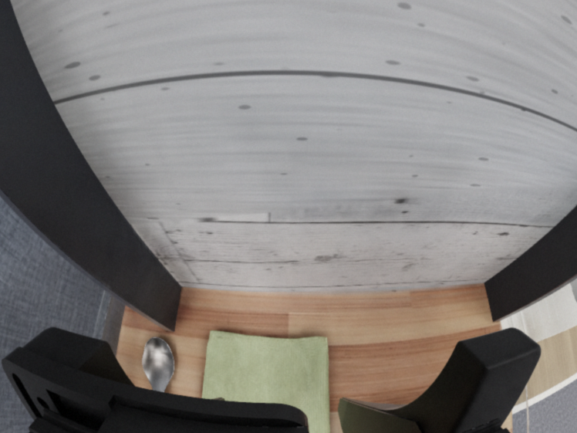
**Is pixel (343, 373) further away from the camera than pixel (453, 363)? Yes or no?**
yes

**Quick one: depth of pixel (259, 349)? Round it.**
21 centimeters

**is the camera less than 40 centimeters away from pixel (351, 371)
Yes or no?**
yes

